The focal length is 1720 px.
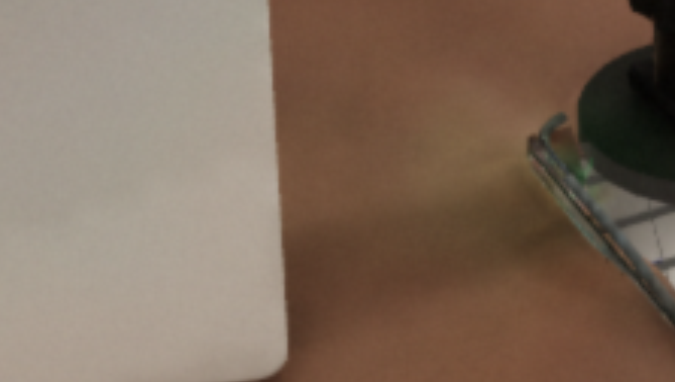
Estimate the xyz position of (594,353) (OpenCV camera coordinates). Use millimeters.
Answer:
(123, 77, 826)

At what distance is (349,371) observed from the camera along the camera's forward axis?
0.829m

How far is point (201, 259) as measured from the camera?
77.4 cm

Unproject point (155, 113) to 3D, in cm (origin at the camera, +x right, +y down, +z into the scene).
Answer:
(-7.6, -3.2, 72.4)

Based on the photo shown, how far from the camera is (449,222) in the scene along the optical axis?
36.06 inches

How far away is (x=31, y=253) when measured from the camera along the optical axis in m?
0.755

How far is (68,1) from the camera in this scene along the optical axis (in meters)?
0.686

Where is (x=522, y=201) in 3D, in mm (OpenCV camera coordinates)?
(99, 6, 926)

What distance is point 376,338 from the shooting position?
847 millimetres

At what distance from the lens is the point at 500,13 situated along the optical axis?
108.0 cm

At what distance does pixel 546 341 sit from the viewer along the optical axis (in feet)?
2.744

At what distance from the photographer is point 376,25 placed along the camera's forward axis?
1080 millimetres
